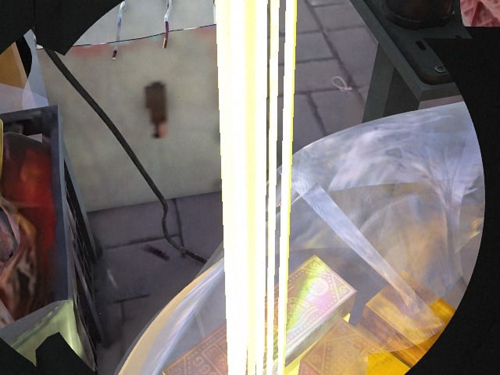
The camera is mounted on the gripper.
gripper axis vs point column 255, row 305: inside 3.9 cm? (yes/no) no
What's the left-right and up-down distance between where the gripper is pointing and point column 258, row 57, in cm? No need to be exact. 0 to the left; 4 up
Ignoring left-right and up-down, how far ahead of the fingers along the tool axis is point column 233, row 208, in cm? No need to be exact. 8
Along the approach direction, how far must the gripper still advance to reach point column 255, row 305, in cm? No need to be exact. 8
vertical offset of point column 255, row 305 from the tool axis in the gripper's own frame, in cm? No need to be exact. 5 down
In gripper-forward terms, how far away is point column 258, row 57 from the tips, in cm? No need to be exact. 5
